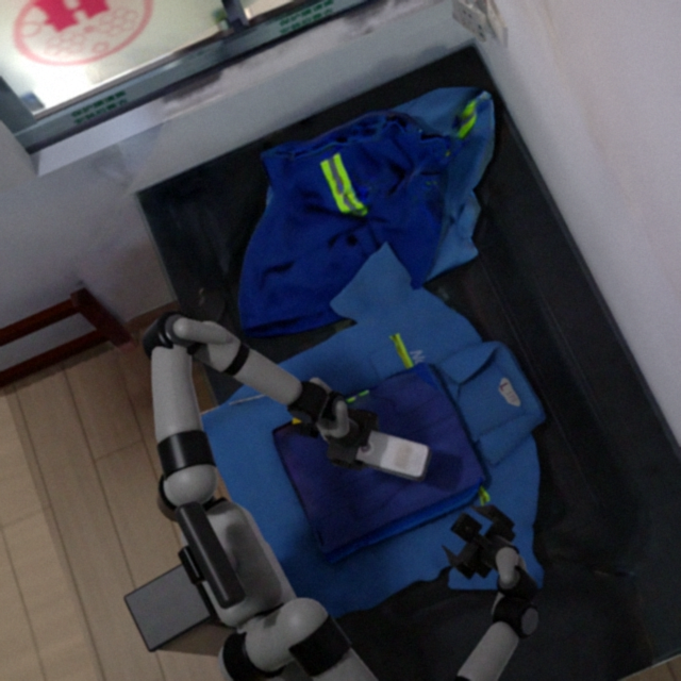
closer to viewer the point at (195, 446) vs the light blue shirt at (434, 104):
point at (195, 446)
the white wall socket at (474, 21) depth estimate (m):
2.55
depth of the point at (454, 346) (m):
2.63
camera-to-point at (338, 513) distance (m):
2.53
